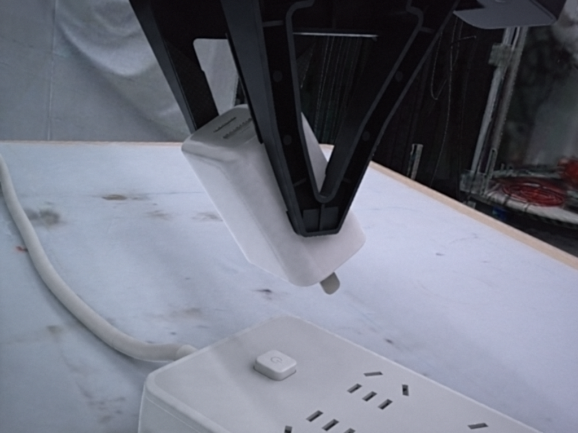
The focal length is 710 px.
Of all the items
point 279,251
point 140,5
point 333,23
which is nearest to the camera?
point 333,23

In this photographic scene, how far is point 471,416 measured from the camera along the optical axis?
247 mm

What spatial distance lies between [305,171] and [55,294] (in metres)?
0.195

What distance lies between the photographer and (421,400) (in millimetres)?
252

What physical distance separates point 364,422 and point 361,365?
0.037 metres

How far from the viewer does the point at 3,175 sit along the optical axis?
0.484 meters

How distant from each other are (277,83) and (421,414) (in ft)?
0.417

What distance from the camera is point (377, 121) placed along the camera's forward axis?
0.204m

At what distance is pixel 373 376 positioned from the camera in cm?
26.2

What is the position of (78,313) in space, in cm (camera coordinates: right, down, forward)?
(-9.6, 4.4, 32.4)

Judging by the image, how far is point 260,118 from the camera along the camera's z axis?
0.617ft

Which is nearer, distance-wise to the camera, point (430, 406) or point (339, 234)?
point (339, 234)

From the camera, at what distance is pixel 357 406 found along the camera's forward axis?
242 mm

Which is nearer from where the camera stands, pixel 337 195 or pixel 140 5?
pixel 337 195

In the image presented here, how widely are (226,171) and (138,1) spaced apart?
0.233 feet

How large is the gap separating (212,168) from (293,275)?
0.132ft

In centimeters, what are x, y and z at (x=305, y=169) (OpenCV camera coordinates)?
(0.5, -1.3, 19.6)

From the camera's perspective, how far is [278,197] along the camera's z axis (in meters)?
0.200

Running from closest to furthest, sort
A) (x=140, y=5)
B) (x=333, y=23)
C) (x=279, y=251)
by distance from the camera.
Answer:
(x=333, y=23), (x=279, y=251), (x=140, y=5)

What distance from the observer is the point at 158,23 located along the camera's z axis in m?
0.224

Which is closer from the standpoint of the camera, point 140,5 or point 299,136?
point 299,136

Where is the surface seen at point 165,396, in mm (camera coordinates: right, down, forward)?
(-40, 59, 231)

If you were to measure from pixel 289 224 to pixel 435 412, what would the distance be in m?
0.093
